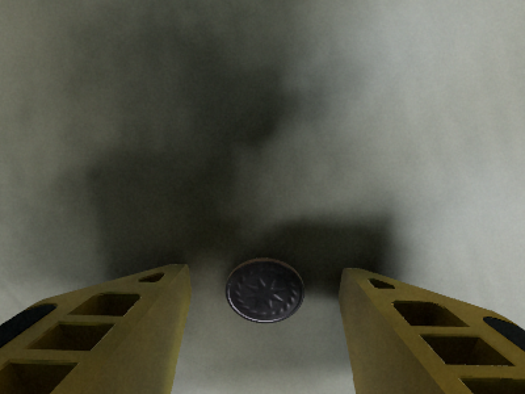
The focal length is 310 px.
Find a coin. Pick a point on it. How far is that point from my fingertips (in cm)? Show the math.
Where the fingertips would meet: at (263, 280), depth ≈ 9.4 cm
Coin: at (256, 302), depth ≈ 9.5 cm
Ahead = object depth − fingertip depth = 9.5 − 9.4 = 0.1 cm
Right of the fingertips ≈ -0.2 cm
Down from the fingertips ≈ 0.8 cm
Distance = √(ahead² + right² + down²) = √(0.1² + (-0.2)² + 0.8²) = 0.8 cm
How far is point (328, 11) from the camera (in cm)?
6.7
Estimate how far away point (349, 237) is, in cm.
8.8
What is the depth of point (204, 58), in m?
0.07
